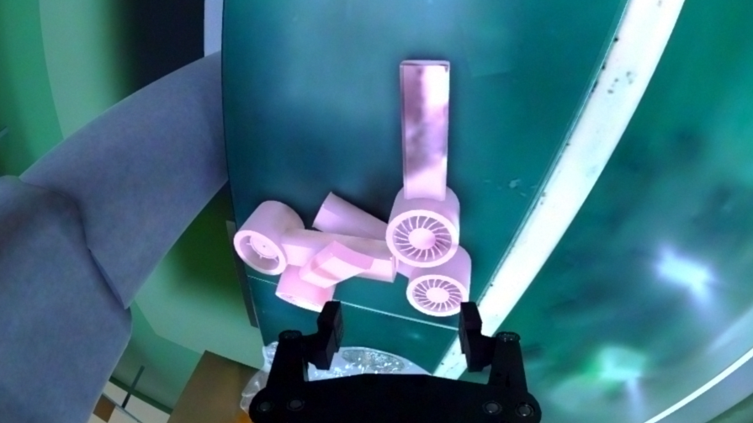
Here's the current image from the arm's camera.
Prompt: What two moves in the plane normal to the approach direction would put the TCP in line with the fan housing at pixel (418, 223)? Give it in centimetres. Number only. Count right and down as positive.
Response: 1.0, -0.4

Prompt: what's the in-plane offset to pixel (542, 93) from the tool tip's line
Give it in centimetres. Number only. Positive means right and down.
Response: 10.4, -11.2

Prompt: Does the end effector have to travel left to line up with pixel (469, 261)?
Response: no

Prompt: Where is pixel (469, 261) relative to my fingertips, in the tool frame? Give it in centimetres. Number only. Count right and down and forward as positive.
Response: 6.2, 5.2, 18.0

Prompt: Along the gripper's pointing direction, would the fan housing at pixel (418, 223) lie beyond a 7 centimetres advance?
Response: yes

